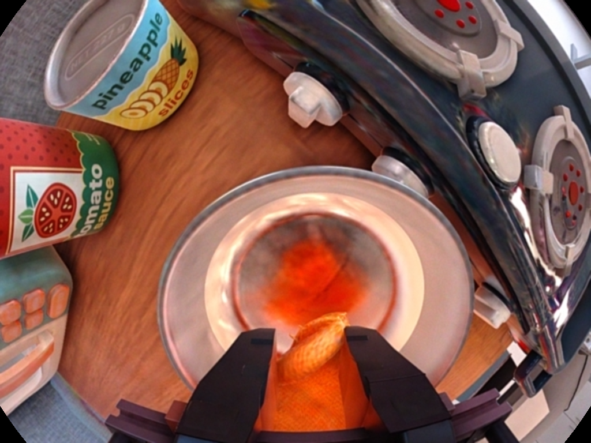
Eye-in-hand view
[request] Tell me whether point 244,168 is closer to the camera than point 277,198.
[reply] no
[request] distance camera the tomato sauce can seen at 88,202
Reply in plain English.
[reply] 9.1 centimeters.
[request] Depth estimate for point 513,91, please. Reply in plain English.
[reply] 6.4 centimeters, roughly.
